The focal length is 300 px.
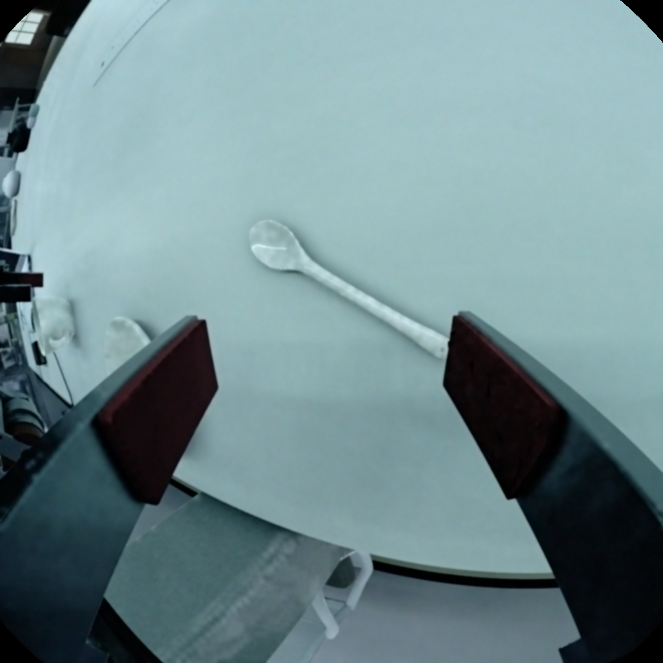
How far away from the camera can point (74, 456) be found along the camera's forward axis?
1.11 inches

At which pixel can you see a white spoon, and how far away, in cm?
[277, 255], 15.9 cm

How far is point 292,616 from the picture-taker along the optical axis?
0.214 metres

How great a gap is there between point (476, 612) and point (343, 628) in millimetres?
555

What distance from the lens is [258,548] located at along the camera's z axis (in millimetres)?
212

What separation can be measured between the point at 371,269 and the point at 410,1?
0.161 meters

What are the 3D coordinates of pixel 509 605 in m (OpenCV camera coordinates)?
(0.748, 1.151, 0.740)

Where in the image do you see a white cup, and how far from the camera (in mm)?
(52,314), 331 mm

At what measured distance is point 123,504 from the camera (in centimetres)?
3.6

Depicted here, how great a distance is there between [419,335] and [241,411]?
141 millimetres

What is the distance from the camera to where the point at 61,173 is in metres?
0.339

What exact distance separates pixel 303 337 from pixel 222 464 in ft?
0.518

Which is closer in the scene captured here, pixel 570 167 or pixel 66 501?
pixel 66 501

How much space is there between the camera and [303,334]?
167mm

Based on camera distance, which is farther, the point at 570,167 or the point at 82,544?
the point at 570,167

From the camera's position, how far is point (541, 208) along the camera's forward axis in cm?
9.9

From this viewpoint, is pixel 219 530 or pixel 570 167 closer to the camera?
pixel 570 167

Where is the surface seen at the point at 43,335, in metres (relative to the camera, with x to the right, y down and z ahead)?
(-0.440, 0.005, 0.315)

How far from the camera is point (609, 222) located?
8.5cm
